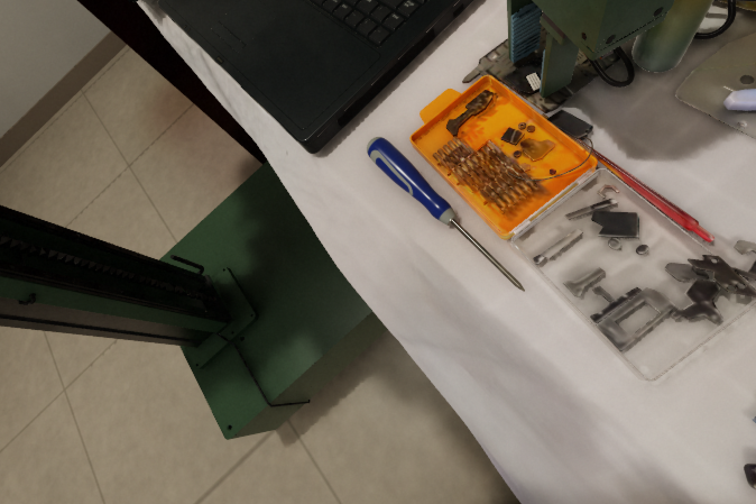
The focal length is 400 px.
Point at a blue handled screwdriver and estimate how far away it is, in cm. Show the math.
Location: (441, 212)
Edge pixels: (370, 140), (517, 287)
Size in pixels = √((517 - 370)² + (287 - 140)²) = 208 px
Physical size ≈ 16.9 cm
Distance from the camera = focal length × physical size / size in pixels = 400 × 16.9 / 208 = 32.5 cm
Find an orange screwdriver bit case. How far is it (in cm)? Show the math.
Location: (504, 200)
Edge pixels: (449, 88), (704, 343)
Size in pixels = √((704 - 449)² + (343 - 88)²) = 361 px
Physical size ≈ 26.7 cm
Distance from the camera = focal length × physical size / size in pixels = 400 × 26.7 / 361 = 29.6 cm
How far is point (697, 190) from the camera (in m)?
0.278
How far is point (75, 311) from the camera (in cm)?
64.1
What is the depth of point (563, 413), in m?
0.274
